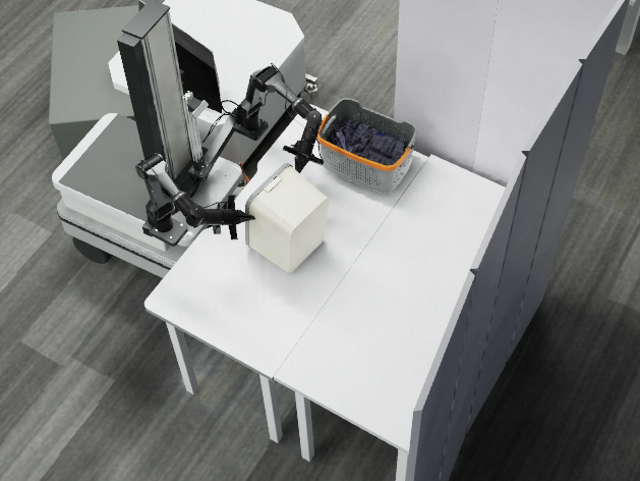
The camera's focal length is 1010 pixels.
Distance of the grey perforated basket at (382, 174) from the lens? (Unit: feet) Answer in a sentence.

The grey perforated basket at (382, 174) sits 13.2 feet from the camera.

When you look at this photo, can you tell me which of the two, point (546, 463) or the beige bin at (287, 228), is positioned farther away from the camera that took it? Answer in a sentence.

Between the beige bin at (287, 228) and point (546, 463), the one that lies farther from the camera is point (546, 463).

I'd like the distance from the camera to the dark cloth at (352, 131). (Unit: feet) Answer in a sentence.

The distance from the camera to the dark cloth at (352, 131) is 13.9 feet.

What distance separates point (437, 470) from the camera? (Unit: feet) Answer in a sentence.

The depth of point (437, 470) is 11.1 feet.

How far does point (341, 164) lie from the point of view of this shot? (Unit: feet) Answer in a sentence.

Point (341, 164) has a depth from the camera of 13.5 feet.

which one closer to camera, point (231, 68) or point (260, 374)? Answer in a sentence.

The nearer to the camera, of point (231, 68) and point (260, 374), is point (260, 374).

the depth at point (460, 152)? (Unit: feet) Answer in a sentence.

The scene depth at point (460, 152) is 13.7 feet.

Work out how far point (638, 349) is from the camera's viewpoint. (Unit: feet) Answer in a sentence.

From the lens, point (638, 349) is about 14.8 feet away.

